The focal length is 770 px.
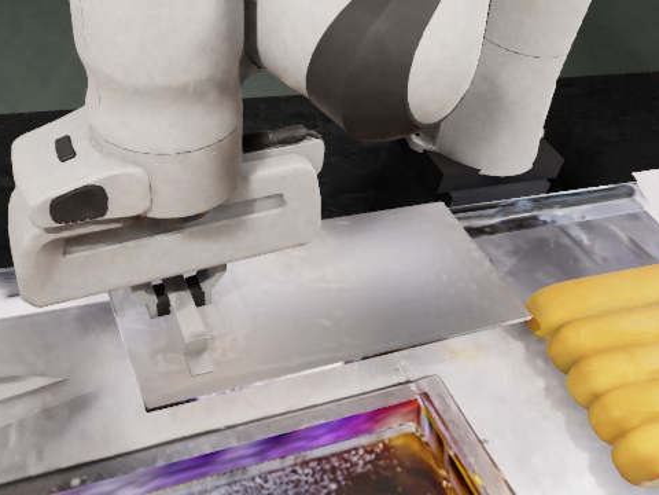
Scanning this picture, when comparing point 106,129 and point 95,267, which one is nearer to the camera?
point 106,129

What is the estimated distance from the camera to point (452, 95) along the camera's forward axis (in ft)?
1.310

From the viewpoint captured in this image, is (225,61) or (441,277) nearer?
(225,61)

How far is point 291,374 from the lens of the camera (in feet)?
1.739

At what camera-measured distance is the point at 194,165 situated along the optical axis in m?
0.421

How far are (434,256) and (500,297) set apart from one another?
0.064 meters

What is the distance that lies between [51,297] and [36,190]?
88 mm

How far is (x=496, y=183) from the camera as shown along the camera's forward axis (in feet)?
2.914

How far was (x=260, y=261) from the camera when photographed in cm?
60.5

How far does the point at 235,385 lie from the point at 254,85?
6.468 feet

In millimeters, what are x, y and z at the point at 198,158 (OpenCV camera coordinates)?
(-71, -48, 420)

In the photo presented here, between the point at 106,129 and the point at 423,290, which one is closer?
the point at 106,129

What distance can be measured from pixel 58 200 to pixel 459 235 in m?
0.368

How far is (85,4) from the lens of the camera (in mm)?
363

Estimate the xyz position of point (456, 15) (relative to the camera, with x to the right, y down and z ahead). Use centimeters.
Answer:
(6.2, -11.2, 37.4)

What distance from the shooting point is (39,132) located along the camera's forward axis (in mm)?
447

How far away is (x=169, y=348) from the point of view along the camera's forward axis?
1.727 ft
